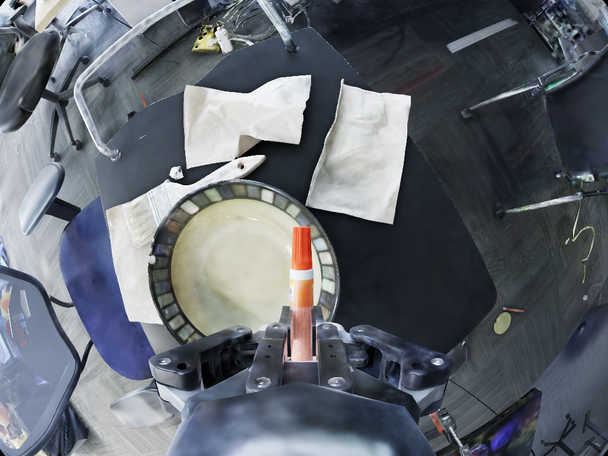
farther from viewpoint the off-white cloth located at (355, 159) vs the black chair located at (61, 97) ... The black chair.
the point at (392, 304) vs the point at (364, 27) farther ... The point at (364, 27).
additional distance the point at (463, 114) beyond the point at (263, 159) ... 68.1 cm.
depth to the point at (249, 250) ... 28.9 cm.
Euclidean distance the point at (463, 114) to the point at (249, 250) ... 118.8 cm.
